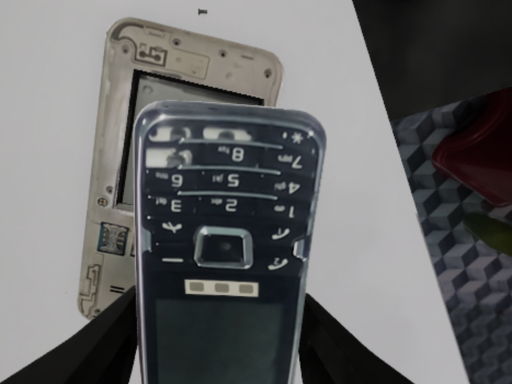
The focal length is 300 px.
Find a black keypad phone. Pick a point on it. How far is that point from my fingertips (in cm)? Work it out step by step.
Where the fingertips would meet: pixel (220, 303), depth ≈ 10.6 cm
Black keypad phone: pixel (205, 282), depth ≈ 8.9 cm
Forward = object depth - fingertip depth = 8.9 - 10.6 = -1.7 cm
Right of the fingertips ≈ -0.4 cm
Down from the fingertips ≈ -1.3 cm
Straight-line distance = sqrt(forward^2 + right^2 + down^2) = sqrt((-1.7)^2 + (-0.4)^2 + (-1.3)^2) = 2.2 cm
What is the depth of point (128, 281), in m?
0.14
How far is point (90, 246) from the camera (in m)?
0.14
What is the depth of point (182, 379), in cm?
10.1
